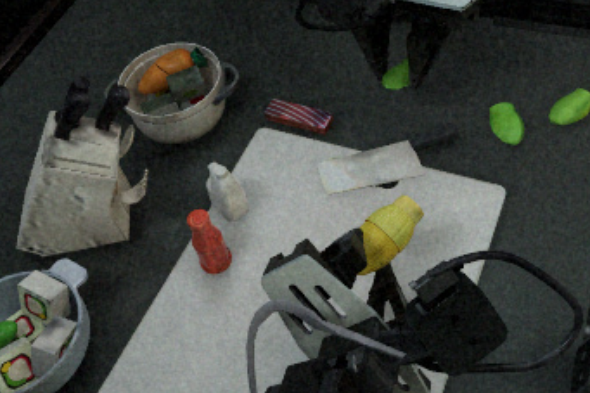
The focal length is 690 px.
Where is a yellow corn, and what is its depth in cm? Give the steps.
Position in the image: (383, 238)
Endpoints: (368, 218), (399, 252)
Size in the image = √((399 − 368)² + (252 − 218)²) = 46 px
Actual size ≈ 3.8 cm
Distance = focal length × actual size / size in the image = 690 × 3.8 / 46 = 57.0 cm
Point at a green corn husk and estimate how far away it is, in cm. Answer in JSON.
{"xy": [509, 128], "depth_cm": 73.5}
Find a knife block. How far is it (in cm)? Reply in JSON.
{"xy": [87, 180], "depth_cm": 62.5}
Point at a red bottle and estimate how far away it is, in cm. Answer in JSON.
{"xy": [218, 262], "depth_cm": 65.2}
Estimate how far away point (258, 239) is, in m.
0.684
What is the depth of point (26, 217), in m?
0.650
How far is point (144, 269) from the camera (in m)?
0.684
